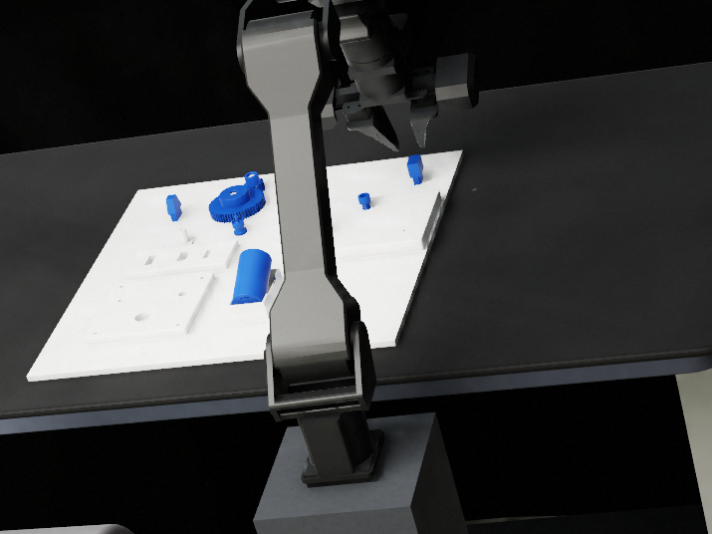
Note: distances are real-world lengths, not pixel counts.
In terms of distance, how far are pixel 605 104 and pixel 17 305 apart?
67.6cm

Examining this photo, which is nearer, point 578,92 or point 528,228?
point 528,228

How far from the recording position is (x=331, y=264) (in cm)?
189.5

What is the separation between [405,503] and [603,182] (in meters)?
0.543

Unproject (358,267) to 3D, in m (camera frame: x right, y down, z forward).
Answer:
(0.003, 0.000, 2.219)

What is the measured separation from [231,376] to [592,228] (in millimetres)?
388

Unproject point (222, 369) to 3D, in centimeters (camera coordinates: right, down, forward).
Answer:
(-12.8, 9.8, 212.1)

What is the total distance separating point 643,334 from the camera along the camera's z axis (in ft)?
6.528

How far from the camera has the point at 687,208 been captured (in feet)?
7.127

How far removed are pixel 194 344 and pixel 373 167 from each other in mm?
355

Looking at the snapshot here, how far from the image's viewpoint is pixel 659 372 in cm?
196.8

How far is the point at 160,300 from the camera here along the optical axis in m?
2.244

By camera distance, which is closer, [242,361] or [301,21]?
[301,21]

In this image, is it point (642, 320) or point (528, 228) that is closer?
point (642, 320)

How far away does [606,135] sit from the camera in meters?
2.354

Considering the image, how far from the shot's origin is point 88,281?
7.676 ft

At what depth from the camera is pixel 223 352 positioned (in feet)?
7.008

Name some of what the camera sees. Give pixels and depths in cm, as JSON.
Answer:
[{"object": "thick blue cylinder", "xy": [247, 276], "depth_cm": 217.6}, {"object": "large blue gear", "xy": [247, 199], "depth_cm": 238.9}]
